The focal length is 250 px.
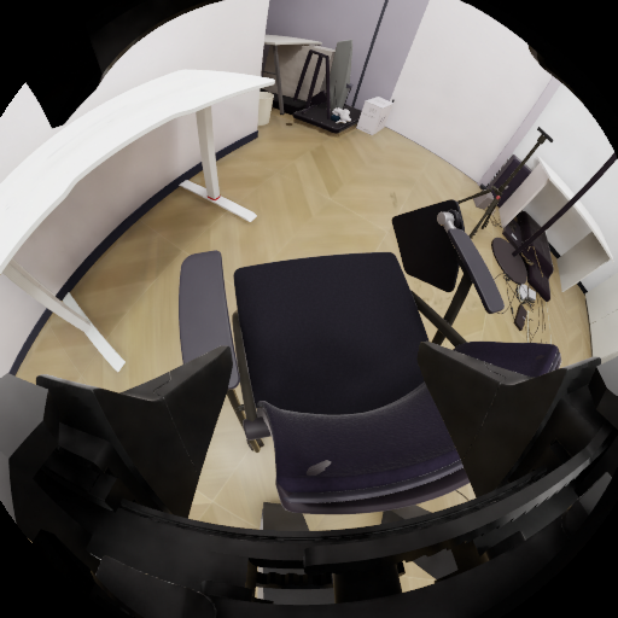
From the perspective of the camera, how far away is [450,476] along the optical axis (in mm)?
167

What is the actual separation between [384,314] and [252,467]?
2.422 feet

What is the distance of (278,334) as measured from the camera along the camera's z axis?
1.739ft

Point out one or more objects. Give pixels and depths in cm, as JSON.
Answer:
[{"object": "tripod", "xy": [491, 205], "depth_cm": 130.1}, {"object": "black chair", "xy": [347, 360], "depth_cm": 53.1}]

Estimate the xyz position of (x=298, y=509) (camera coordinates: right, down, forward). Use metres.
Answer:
(-0.007, 0.141, 0.136)

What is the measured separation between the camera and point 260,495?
2.481ft

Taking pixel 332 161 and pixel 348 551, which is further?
pixel 332 161

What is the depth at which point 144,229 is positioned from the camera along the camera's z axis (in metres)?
1.14

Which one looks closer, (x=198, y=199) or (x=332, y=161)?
(x=198, y=199)

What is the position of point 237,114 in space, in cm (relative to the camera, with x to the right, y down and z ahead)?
(-48.1, -130.6, 127.4)

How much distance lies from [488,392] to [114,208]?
1500mm

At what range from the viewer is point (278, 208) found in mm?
1323

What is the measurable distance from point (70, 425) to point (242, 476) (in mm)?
975

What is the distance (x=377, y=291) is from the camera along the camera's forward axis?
614 mm

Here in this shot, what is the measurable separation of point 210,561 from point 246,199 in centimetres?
149.7

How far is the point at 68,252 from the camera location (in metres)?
0.81

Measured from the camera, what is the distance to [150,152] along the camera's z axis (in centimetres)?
94.4

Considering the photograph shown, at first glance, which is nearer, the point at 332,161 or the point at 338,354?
the point at 338,354
